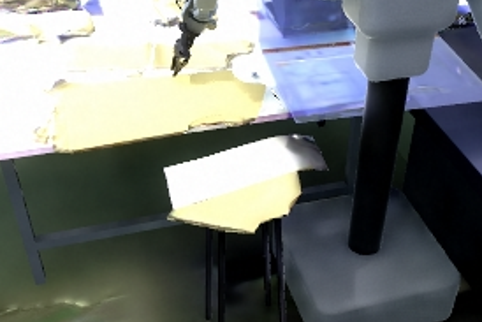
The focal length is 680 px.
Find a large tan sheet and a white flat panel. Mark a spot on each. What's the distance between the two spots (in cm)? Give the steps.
Large tan sheet: at (145, 99), depth: about 234.3 cm
White flat panel: at (189, 175), depth: about 222.0 cm
Offset across the image: about 31.7 cm
Depth offset = 234.3 - 222.0 = 12.3 cm
Distance = sqrt(offset across the image^2 + depth offset^2) = sqrt(31.7^2 + 12.3^2) = 34.0 cm
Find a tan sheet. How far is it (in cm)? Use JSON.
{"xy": [259, 208], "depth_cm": 213.4}
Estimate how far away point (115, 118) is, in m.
2.24
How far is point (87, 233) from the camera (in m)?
2.63
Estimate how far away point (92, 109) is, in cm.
227.6
